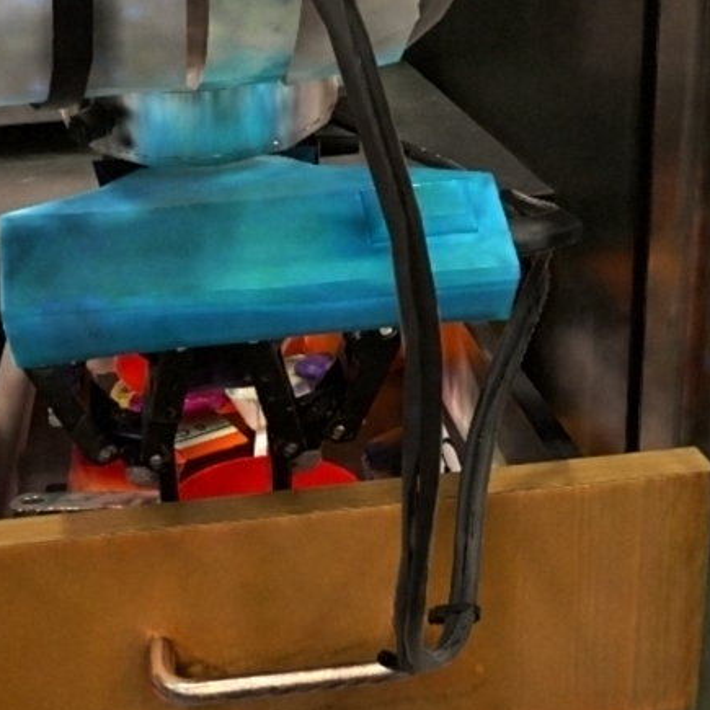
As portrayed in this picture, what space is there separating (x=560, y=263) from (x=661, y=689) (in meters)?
0.25

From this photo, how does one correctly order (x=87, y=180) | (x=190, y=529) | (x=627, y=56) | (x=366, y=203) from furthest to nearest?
(x=87, y=180)
(x=627, y=56)
(x=190, y=529)
(x=366, y=203)

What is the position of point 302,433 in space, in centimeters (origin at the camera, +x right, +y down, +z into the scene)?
(-2.0, 2.9, 47.2)

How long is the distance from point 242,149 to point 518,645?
24.8cm

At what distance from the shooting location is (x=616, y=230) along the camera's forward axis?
0.59 metres

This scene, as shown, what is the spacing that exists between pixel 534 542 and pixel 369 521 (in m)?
0.07

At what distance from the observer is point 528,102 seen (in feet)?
2.39

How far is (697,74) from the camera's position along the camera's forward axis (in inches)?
19.45

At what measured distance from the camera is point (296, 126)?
1.205 feet

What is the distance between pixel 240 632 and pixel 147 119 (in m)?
0.22

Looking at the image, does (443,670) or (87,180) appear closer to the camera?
(443,670)

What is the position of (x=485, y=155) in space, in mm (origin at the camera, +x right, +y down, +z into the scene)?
(78, -119, 759)

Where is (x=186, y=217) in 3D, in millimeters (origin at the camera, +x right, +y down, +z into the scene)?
(-45, -37, 334)

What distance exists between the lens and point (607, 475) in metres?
0.49

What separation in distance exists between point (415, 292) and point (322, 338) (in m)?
0.58

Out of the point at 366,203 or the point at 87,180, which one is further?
the point at 87,180

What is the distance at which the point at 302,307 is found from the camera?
1.070 ft

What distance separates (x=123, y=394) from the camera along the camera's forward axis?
2.441 ft

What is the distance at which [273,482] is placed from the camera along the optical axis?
1.584 feet

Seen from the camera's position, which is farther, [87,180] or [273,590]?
[87,180]

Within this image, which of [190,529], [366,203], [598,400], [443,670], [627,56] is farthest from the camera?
[598,400]

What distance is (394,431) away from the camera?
69.2 centimetres

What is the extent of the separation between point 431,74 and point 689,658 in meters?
0.61
